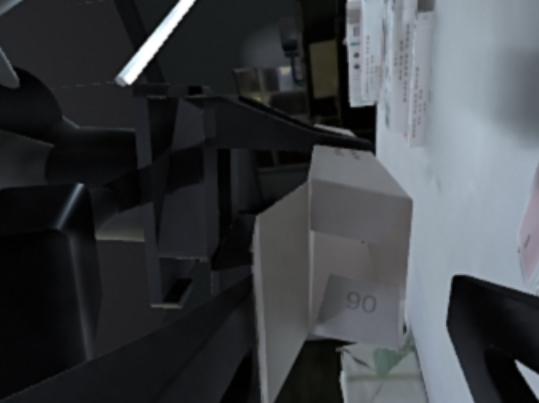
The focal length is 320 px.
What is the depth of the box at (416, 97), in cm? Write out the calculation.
Physical size ≈ 19.2 cm
Opposite edges: (413, 148), (422, 9)
Size in pixels = √((422 − 413)² + (148 − 9)²) = 139 px
Distance from the camera = focal length × physical size / size in pixels = 320 × 19.2 / 139 = 44.2 cm
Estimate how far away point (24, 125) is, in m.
0.155
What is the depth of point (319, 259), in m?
0.139
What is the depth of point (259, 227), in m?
0.061
